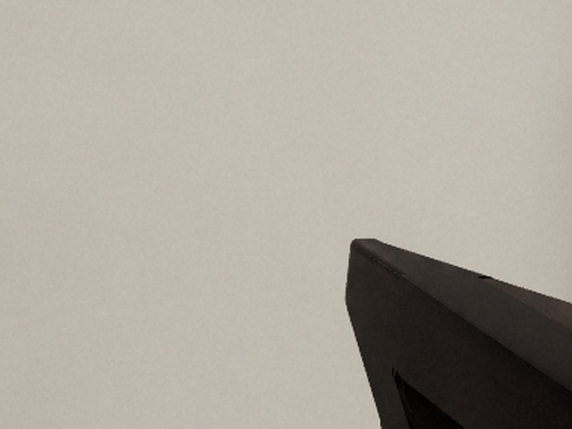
the surface at (400, 269)–the surface at (332, 163) distance: 14.9 centimetres.
farthest of the surface at (332, 163) and the surface at (397, 391): The surface at (332, 163).
range the surface at (21, 185) to the surface at (522, 58): 13.4 centimetres.
nearer of the surface at (400, 269) and the surface at (21, 185): The surface at (400, 269).
the surface at (308, 398) observed depth: 30.7 centimetres.
distance between the surface at (308, 398) and the surface at (397, 391): 15.3 centimetres.
estimated depth of the surface at (522, 58): 31.0 centimetres.
the surface at (337, 210) distance to camera: 30.4 centimetres.
